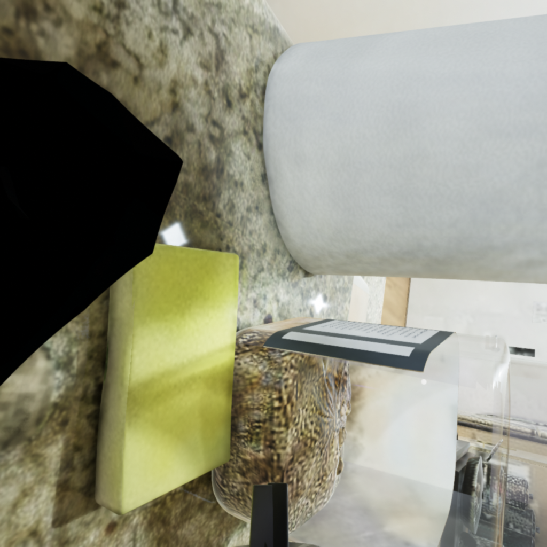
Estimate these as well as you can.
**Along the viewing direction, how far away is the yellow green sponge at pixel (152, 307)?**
About 6.9 inches.

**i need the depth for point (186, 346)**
About 7.5 inches.

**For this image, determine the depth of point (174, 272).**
About 7.2 inches.

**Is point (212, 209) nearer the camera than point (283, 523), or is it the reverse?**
Point (283, 523).

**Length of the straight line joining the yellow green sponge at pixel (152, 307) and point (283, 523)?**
About 3.9 inches.

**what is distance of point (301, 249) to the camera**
About 11.5 inches.

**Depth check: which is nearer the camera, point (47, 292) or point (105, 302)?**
Point (47, 292).

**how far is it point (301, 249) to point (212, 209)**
About 3.4 inches.

